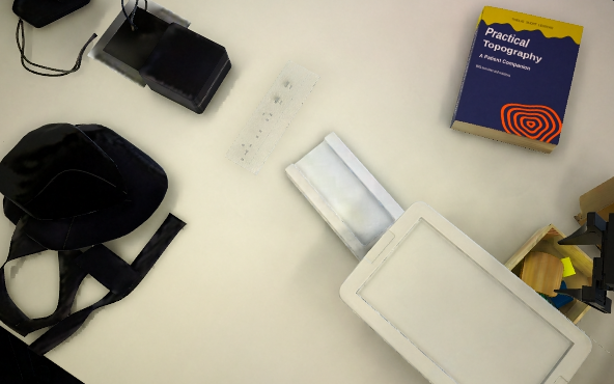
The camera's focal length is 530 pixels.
Query: Say the depth of the blue book at x=505, y=72.
A: 96.8 cm
B: 47.8 cm
Result: A: 96.8 cm
Query: dist the white tray at x=330, y=181 to the black box at x=185, y=61?
A: 66.1 cm
B: 126.6 cm
C: 34.5 cm
D: 18.0 cm
Result: C: 34.5 cm
Query: Measure how far the black strap bag at x=67, y=176 and the blue book at x=505, y=72 are from each other.
A: 79.9 cm
B: 36.8 cm
C: 25.0 cm
D: 54.2 cm
Result: A: 79.9 cm
Query: Camera-to-pixel x=95, y=281 range?
A: 188.1 cm
B: 95.3 cm
Result: B: 95.3 cm
Query: Depth to the black strap bag at x=67, y=176, please.
A: 14.5 cm
B: 49.7 cm
C: 92.1 cm
D: 26.8 cm
Result: C: 92.1 cm
Query: At what distance from the camera does the white tray at x=330, y=181 appear?
A: 195.5 cm
B: 96.6 cm
Result: B: 96.6 cm
Query: In this image, is pixel x=83, y=101 over 60 cm away from the camera?
A: Yes
B: No
Result: A: Yes
